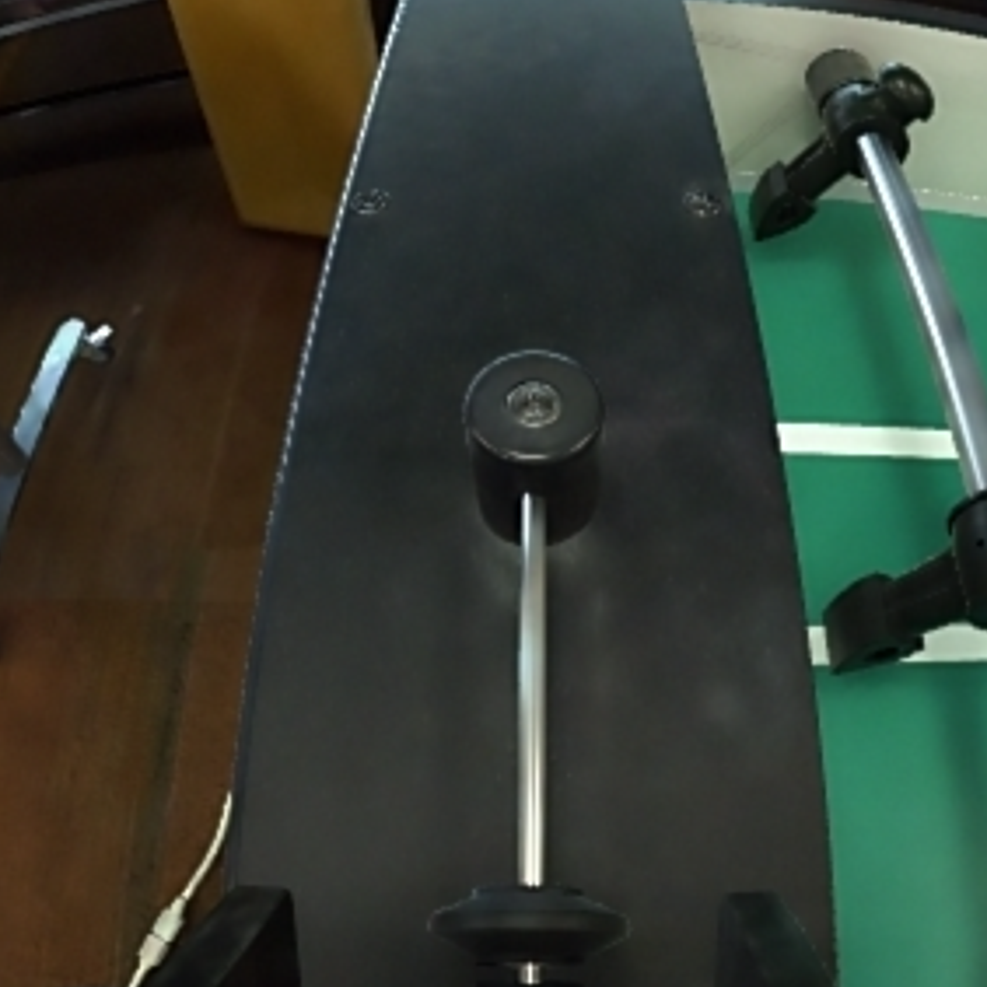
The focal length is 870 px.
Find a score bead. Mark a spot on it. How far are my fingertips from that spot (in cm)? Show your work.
Where the fingertips would meet: pixel (502, 950), depth ≈ 10.3 cm
Score bead: pixel (540, 932), depth ≈ 11.7 cm
Forward = object depth − fingertip depth = 11.7 − 10.3 = 1.4 cm
Right of the fingertips ≈ 0.5 cm
Down from the fingertips ≈ 0.3 cm
Straight-line distance = √(forward² + right² + down²) = √(1.4² + 0.5² + 0.3²) = 1.5 cm
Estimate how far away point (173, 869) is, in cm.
96.2
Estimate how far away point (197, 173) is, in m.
1.557
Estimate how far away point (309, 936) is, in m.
0.148
